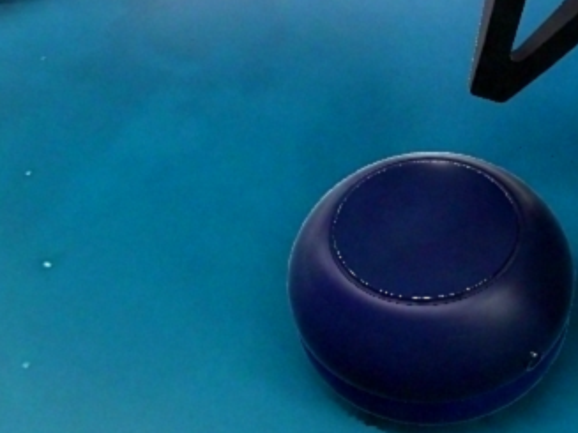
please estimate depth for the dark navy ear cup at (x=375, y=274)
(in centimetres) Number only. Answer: 20.2
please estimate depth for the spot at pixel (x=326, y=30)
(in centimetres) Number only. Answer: 34.9
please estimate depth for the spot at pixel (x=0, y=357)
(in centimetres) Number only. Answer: 26.1
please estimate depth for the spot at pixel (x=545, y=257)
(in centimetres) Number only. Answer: 20.2
